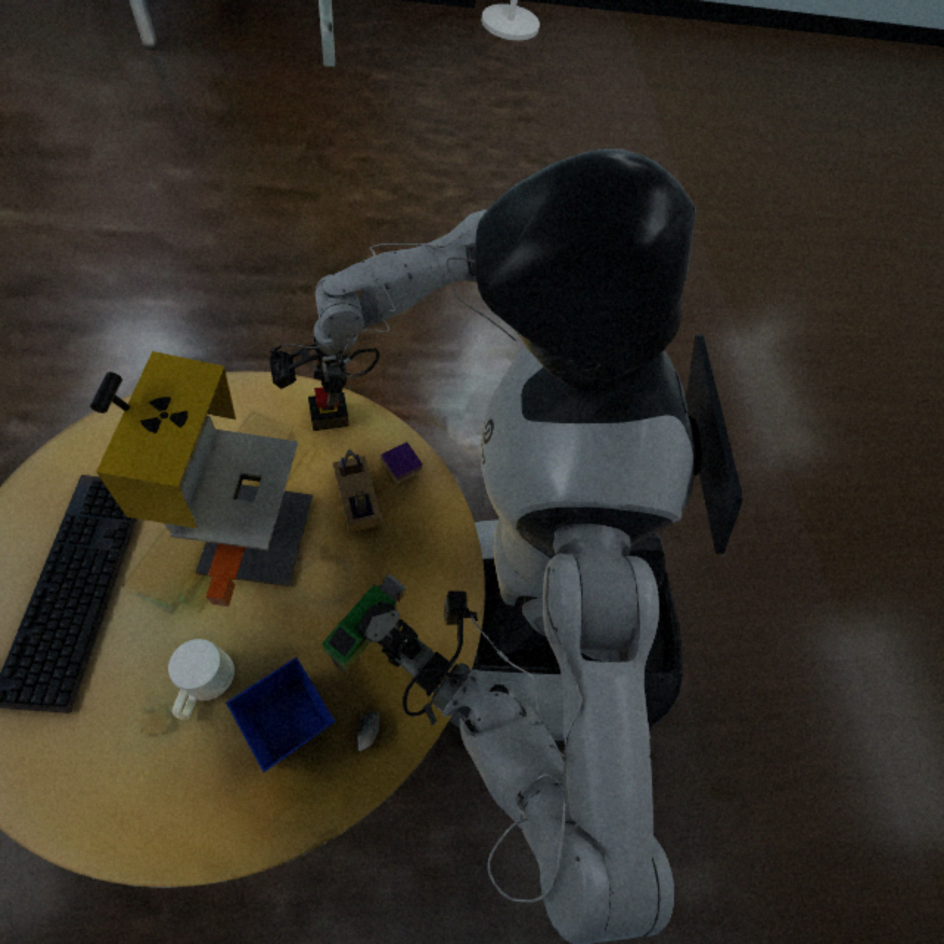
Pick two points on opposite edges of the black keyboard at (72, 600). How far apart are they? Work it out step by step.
Real size ≈ 12.9 cm
Opposite edges: (35, 588), (106, 612)
Apparent size = sqrt((106 - 35)^2 + (612 - 588)^2) = 75 px
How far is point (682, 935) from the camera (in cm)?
163.8
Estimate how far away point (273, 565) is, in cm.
121.2
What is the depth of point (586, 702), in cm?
66.2
